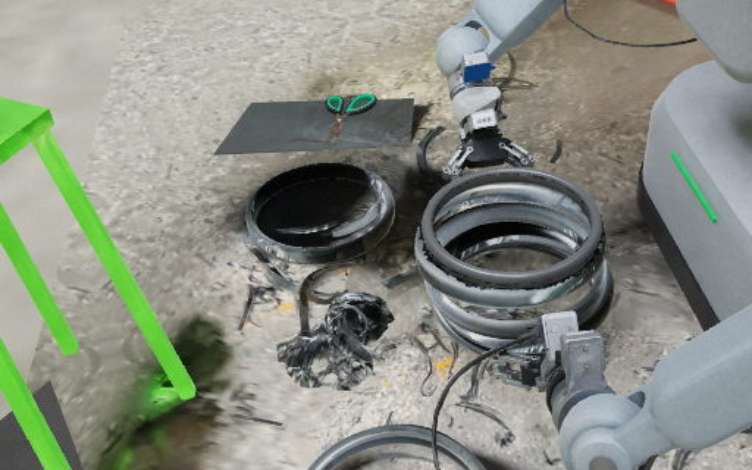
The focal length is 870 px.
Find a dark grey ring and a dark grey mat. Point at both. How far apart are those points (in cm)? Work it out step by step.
Dark grey ring: pixel (476, 278), depth ≈ 114.6 cm
Dark grey mat: pixel (309, 116), depth ≈ 181.6 cm
Offset in the image plane ≈ 40.7 cm
Depth offset = 181.6 - 114.6 = 67.0 cm
Total distance = sqrt(offset in the image plane^2 + depth offset^2) = sqrt(40.7^2 + 67.0^2) = 78.4 cm
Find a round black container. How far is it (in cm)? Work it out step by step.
Pixel: (372, 241)
Opposite edges: (246, 221), (394, 206)
Span in pixels = sqrt((394 - 246)^2 + (221 - 206)^2) = 149 px
Real span ≈ 25.8 cm
Distance from the camera = focal length * real span / span in pixels = 870 * 25.8 / 149 = 150.6 cm
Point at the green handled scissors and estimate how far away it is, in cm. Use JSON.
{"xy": [338, 112], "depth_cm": 180.3}
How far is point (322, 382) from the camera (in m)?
1.262
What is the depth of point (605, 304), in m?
1.206
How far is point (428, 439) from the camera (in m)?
1.144
